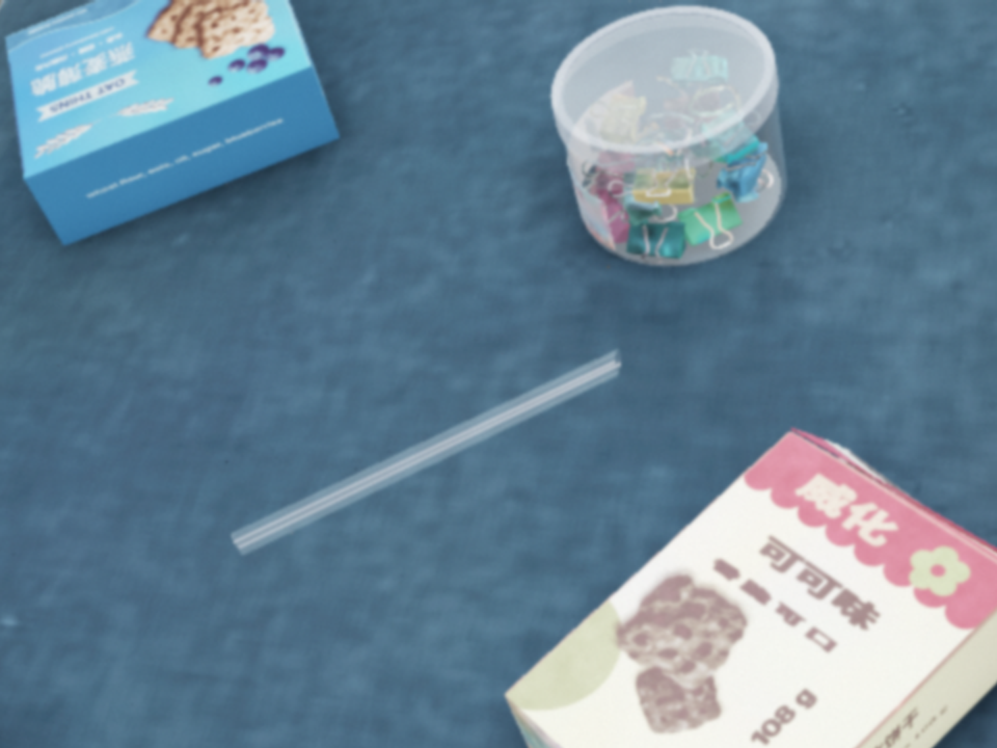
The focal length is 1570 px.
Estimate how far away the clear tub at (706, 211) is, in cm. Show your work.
True size: about 9.3 cm
Edges: (580, 215), (784, 170)
Size in pixels = sqrt((784 - 580)^2 + (215 - 170)^2) = 209 px
Distance from the camera = focal length * true size / size in pixels = 1570 * 9.3 / 209 = 69.9 cm
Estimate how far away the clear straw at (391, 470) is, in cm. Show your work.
True size: about 18.2 cm
Edges: (235, 545), (620, 361)
Size in pixels = sqrt((620 - 235)^2 + (545 - 361)^2) = 427 px
Distance from the camera = focal length * true size / size in pixels = 1570 * 18.2 / 427 = 66.9 cm
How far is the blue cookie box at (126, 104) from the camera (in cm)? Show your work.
True size: about 15.9 cm
Edges: (19, 146), (302, 36)
Size in pixels = sqrt((302 - 19)^2 + (146 - 36)^2) = 304 px
Distance from the camera = focal length * true size / size in pixels = 1570 * 15.9 / 304 = 82.1 cm
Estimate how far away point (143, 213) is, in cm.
84.1
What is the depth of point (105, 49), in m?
0.86
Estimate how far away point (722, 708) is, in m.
0.52
